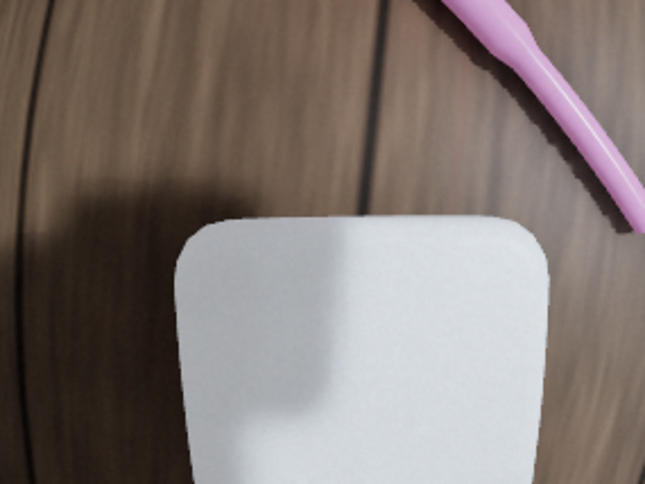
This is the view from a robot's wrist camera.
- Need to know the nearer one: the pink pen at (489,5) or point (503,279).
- point (503,279)
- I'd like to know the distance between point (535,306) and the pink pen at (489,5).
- 6.9 centimetres
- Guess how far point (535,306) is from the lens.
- 7.1 centimetres
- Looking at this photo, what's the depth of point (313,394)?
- 7.4 centimetres
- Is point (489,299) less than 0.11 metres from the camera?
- yes
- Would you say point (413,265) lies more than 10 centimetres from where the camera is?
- no
